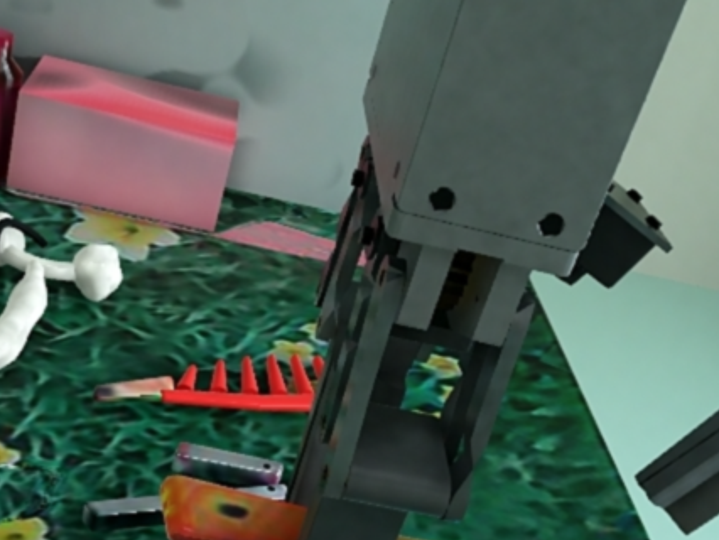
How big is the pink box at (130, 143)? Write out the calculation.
True size: about 14.6 cm
Edges: (15, 118), (229, 165)
Size in the image = sqrt((229 - 15)^2 + (165 - 118)^2) = 219 px
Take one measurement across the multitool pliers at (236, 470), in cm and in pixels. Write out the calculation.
True size: about 5.2 cm
Edges: (174, 455), (278, 481)
Size in the image = sqrt((278 - 174)^2 + (481 - 455)^2) = 107 px
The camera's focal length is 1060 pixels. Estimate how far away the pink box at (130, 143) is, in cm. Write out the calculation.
Depth = focal length * true size / size in the image = 1060 * 14.6 / 219 = 70.7 cm
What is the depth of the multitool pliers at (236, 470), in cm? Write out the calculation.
Depth = focal length * true size / size in the image = 1060 * 5.2 / 107 = 51.5 cm
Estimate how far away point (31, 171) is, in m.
0.724
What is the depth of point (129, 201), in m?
0.737
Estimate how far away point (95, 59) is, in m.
0.780
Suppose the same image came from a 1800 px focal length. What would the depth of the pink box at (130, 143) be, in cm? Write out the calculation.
Depth = focal length * true size / size in the image = 1800 * 14.6 / 219 = 120.0 cm
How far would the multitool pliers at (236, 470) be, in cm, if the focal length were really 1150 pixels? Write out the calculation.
Depth = focal length * true size / size in the image = 1150 * 5.2 / 107 = 55.9 cm
